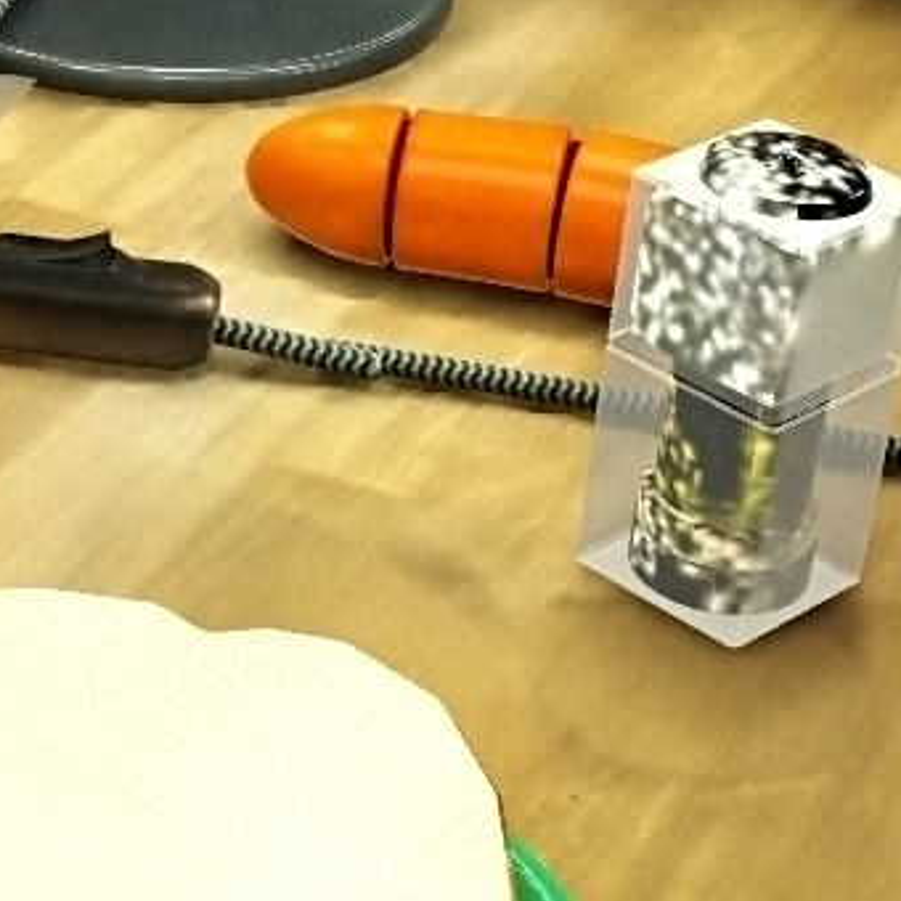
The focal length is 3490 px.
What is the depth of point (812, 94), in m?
0.82
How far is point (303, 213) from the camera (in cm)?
70.7
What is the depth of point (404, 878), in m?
0.45
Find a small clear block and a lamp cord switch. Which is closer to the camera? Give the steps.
Small clear block: pixel (764, 231), depth ≈ 57.1 cm
Lamp cord switch: pixel (176, 303), depth ≈ 66.2 cm
Compare the depths: 57.1 < 66.2
Closer to the camera: small clear block
